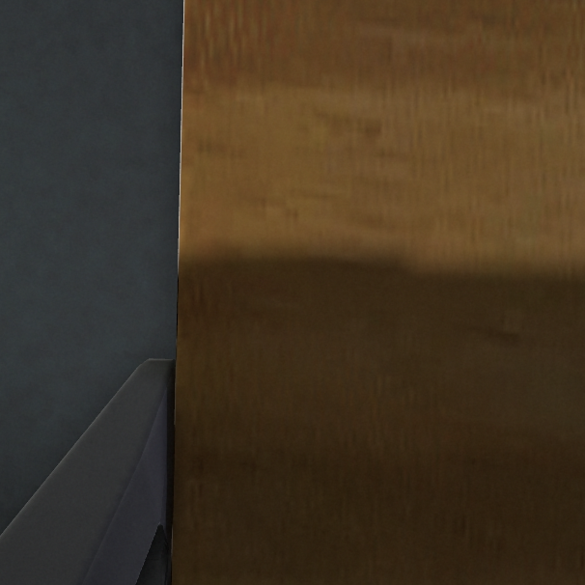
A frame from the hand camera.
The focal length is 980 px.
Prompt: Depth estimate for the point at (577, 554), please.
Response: Around 8.4 cm.

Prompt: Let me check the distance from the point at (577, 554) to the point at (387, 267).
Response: Around 3.0 cm.

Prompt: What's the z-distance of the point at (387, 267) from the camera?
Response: Around 8.4 cm.

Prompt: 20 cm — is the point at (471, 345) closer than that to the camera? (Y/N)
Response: Y.

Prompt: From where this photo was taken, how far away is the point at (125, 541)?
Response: Around 7.1 cm.

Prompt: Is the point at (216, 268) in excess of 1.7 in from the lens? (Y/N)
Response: Y.

